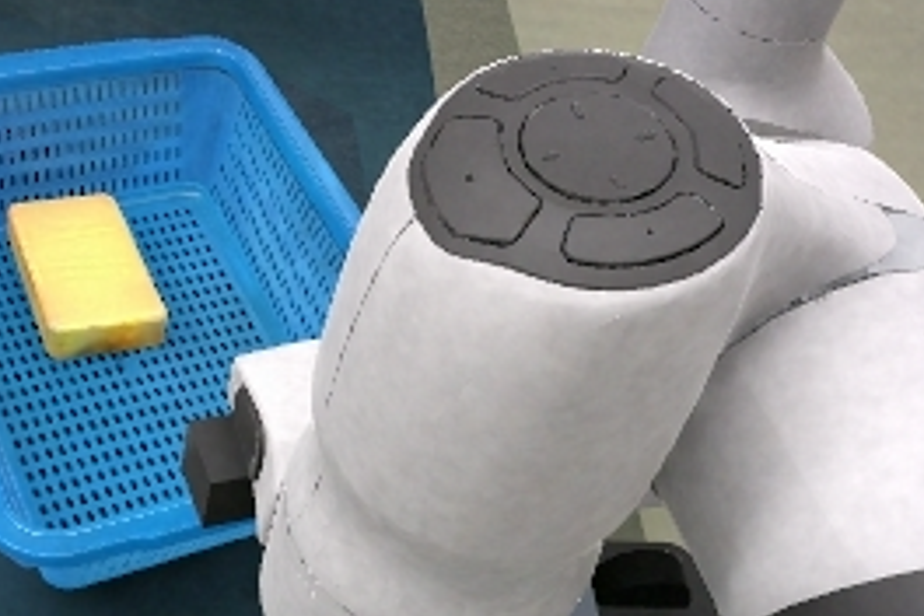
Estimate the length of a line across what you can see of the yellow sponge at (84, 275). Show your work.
Actual size ≈ 7.1 cm
Endpoints: (28, 294), (139, 257)
Apparent size = √((139 − 28)² + (294 − 257)²) = 117 px
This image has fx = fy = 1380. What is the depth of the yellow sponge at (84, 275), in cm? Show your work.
Distance from the camera = focal length × actual size ÷ apparent size = 1380 × 7.1 ÷ 117 = 83.7 cm
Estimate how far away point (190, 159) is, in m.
0.92
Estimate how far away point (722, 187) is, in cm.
27.3
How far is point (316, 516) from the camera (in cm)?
34.8
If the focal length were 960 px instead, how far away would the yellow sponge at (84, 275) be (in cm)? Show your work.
Distance from the camera = focal length × actual size ÷ apparent size = 960 × 7.1 ÷ 117 = 58.3 cm
